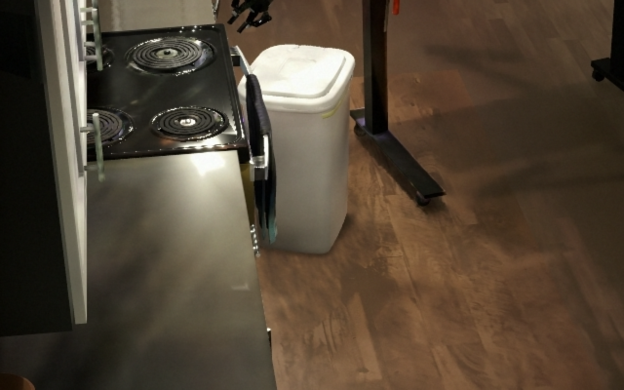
- the point at (304, 331) depth: 16.4 feet.
- distance the point at (569, 181) to the point at (544, 167): 0.4 feet.
- distance the point at (369, 153) to the point at (469, 211): 1.8 feet.
- distant one of the point at (569, 181), the point at (204, 82): The point at (569, 181).
- point-to-point distance the point at (204, 82)–the point at (493, 68): 7.8 feet.
- the point at (369, 153) depth (from camera): 19.6 feet.
- distance camera to the point at (493, 68): 21.5 feet.
- viewer distance to the point at (544, 167): 19.2 feet.
